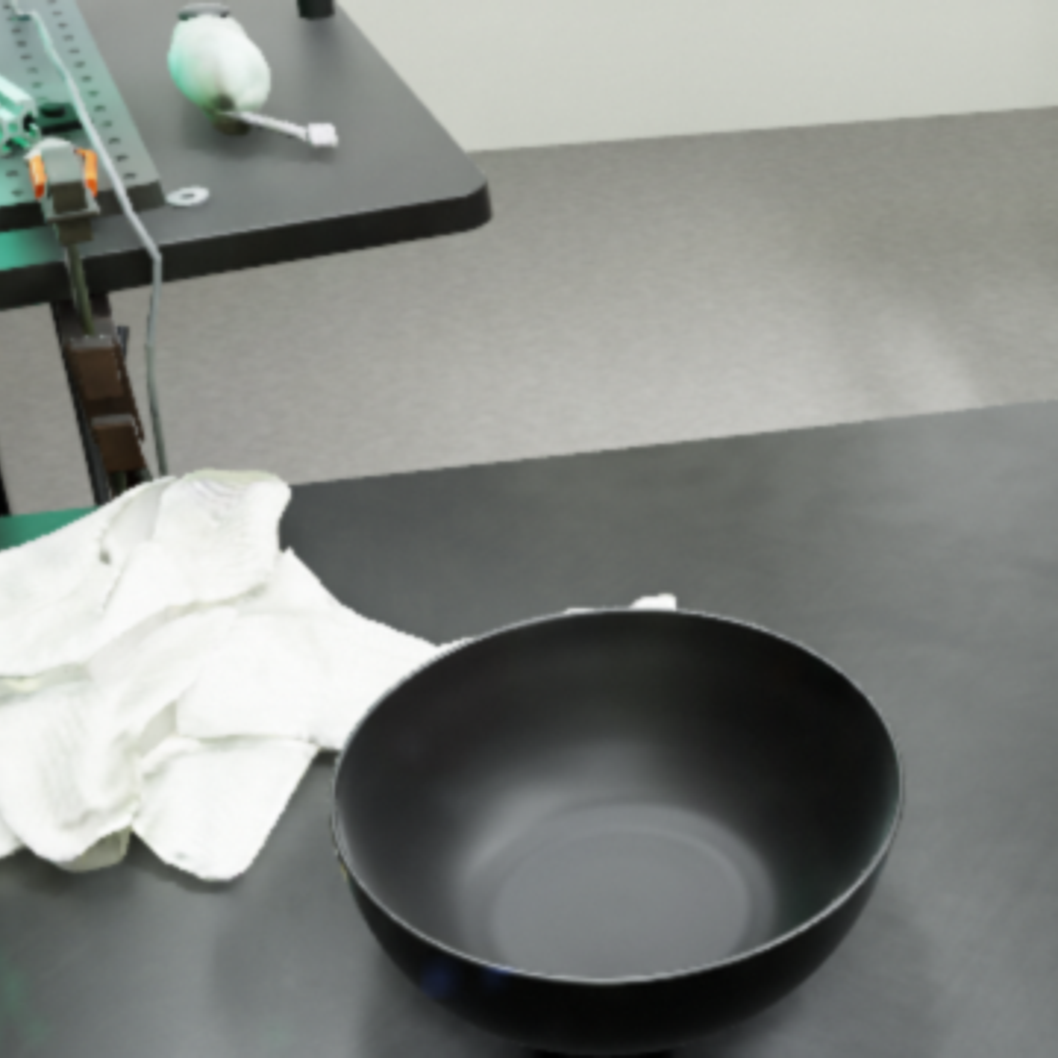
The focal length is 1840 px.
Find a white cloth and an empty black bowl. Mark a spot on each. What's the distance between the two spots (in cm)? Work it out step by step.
White cloth: pixel (48, 750), depth ≈ 61.8 cm
Empty black bowl: pixel (492, 818), depth ≈ 61.1 cm
Difference across the image ≈ 15.2 cm
Depth difference = 61.8 − 61.1 = 0.7 cm
Distance = √(difference across the image² + depth difference²) = √(15.2² + 0.7²) = 15.2 cm
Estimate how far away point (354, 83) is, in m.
1.027
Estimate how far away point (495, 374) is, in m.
2.505
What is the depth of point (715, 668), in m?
0.627
